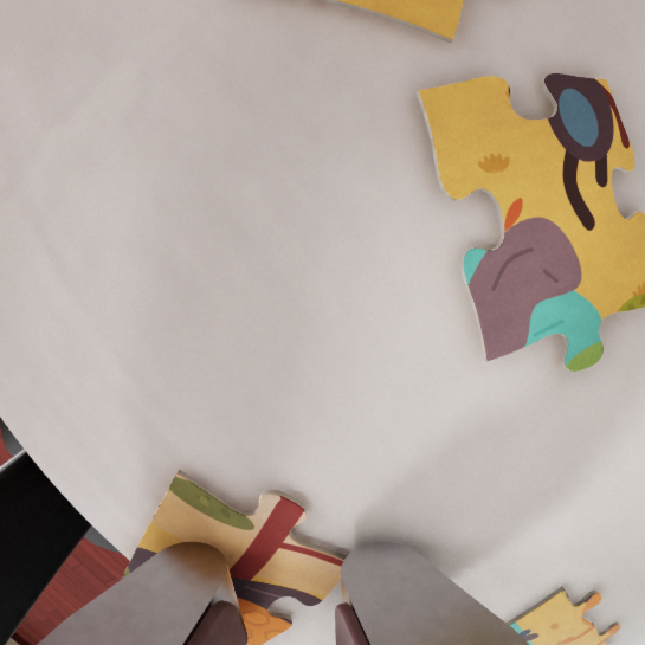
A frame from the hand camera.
Looking at this photo, what's the depth of the surface at (53, 303)?
=> about 76 mm
Depth to the surface at (465, 330), please.
=> about 76 mm
What distance separates the surface at (644, 217) from the camera?
=> about 67 mm
How far does the surface at (328, 94) lie from the point of view of this shot?
=> about 67 mm
Distance of the surface at (489, 479) from the lens?
=> about 83 mm
What's the as-the-crow-flies distance from the surface at (263, 374) to the surface at (53, 303)?
=> about 55 mm
Can you measure the surface at (644, 217) to the surface at (328, 94)?
=> about 80 mm
